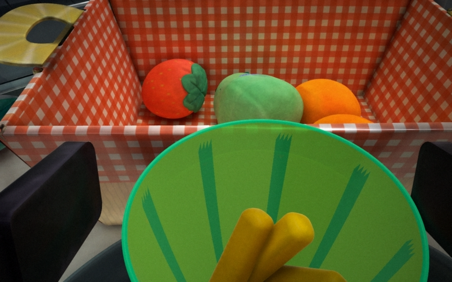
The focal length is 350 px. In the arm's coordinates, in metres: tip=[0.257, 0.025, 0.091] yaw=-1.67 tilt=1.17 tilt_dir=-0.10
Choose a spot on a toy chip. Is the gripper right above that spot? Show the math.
Toy chip: at (274, 255)
Going straight down, the gripper lands at: (246, 229)
Offset right in the picture ≈ 0.011 m
Offset up in the picture ≈ -0.007 m
Picture right, in the arm's axes = (cos(yaw), sin(yaw)) = (cos(-1.67), sin(-1.67)) = (-0.099, -0.995)
Picture up, in the arm's axes = (-sin(yaw), cos(yaw)) = (0.995, -0.099)
Move = offset right * picture right + offset up * picture up = 0.011 * (-0.099, -0.995) + (-0.007) * (0.995, -0.099) = (-0.008, -0.010) m
Goal = tip + move = (0.257, 0.025) + (-0.008, -0.010) = (0.249, 0.015) m
Distance to move = sqrt((-0.008)^2 + (-0.010)^2) = 0.013 m
Lined up (within 0.02 m)? 0.013 < 0.02, so yes
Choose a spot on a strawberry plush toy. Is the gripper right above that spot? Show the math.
Strawberry plush toy: at (174, 84)
Going straight down, the gripper lands at: (246, 229)
Offset right in the picture ≈ -0.049 m
Offset up in the picture ≈ 0.155 m
Picture right, in the arm's axes = (cos(yaw), sin(yaw)) = (cos(-1.67), sin(-1.67)) = (-0.099, -0.995)
Picture up, in the arm's axes = (-sin(yaw), cos(yaw)) = (0.995, -0.099)
Move = offset right * picture right + offset up * picture up = -0.049 * (-0.099, -0.995) + 0.155 * (0.995, -0.099) = (0.159, 0.033) m
Goal = tip + move = (0.257, 0.025) + (0.159, 0.033) = (0.416, 0.058) m
Distance to move = sqrt(0.159^2 + 0.033^2) = 0.162 m
Lined up (within 0.02 m)? 0.162 >= 0.02, so no
